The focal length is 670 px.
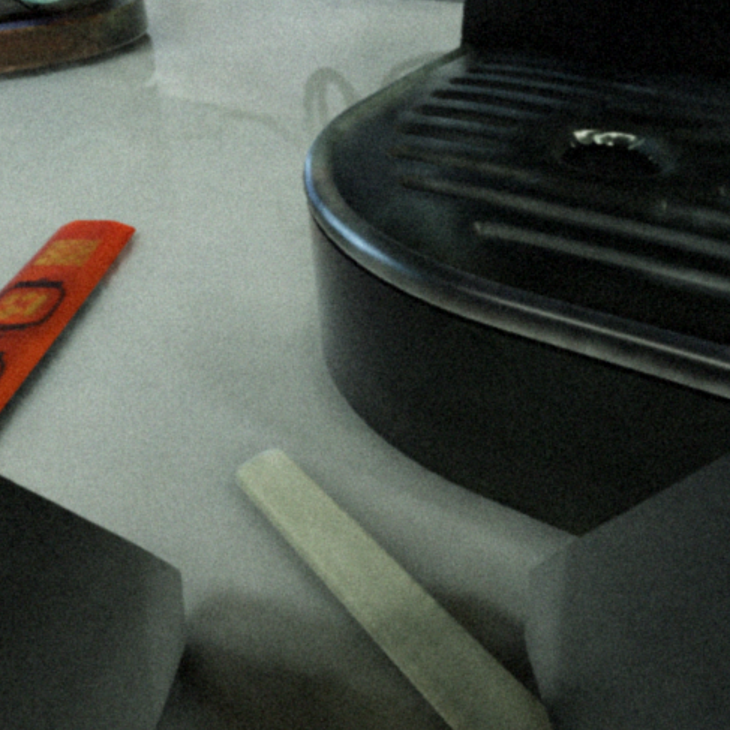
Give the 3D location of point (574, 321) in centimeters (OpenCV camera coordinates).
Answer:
(2.6, -0.6, 8.4)

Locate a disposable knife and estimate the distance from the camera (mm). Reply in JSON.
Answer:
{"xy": [481, 681], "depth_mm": 85}

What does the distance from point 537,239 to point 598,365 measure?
0.085ft

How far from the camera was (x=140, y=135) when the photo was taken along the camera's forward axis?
0.819 feet

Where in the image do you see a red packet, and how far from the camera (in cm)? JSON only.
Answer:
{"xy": [12, 320], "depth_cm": 14.4}

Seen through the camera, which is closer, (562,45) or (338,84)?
(562,45)

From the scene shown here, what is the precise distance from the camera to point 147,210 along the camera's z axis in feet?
0.652

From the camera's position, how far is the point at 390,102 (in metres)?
0.150

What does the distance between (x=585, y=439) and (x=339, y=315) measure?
4.7cm

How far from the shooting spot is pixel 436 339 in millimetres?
98

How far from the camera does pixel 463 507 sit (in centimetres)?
11.1

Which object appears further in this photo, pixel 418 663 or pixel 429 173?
pixel 429 173

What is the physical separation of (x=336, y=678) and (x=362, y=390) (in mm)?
49

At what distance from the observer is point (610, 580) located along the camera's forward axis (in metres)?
0.062

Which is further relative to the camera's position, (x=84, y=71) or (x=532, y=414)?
(x=84, y=71)

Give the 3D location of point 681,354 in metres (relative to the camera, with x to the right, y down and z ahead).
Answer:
(0.037, -0.001, 0.079)

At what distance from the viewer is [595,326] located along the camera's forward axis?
83 millimetres

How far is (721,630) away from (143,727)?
0.062 metres

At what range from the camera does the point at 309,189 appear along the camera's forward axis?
0.117 m
